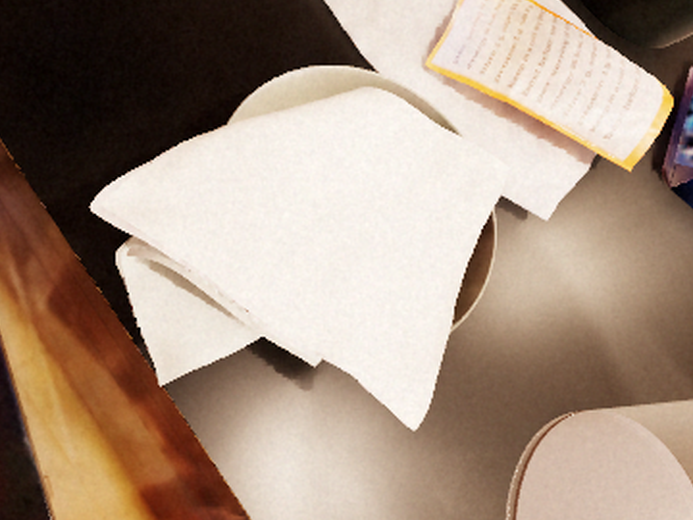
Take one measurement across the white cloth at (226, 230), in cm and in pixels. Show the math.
Physical size: about 18.5 cm
Opposite edges: (90, 207), (465, 270)
Size in pixels = sqrt((465 - 90)^2 + (270 - 207)^2) = 380 px
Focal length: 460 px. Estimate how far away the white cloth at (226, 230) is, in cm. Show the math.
Distance from the camera = focal length * physical size / size in pixels = 460 * 18.5 / 380 = 22.4 cm
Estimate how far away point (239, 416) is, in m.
0.247
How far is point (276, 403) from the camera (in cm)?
25.6
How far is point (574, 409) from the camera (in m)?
0.317
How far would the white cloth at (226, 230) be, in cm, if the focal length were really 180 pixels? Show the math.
Distance from the camera = focal length * physical size / size in pixels = 180 * 18.5 / 380 = 8.8 cm
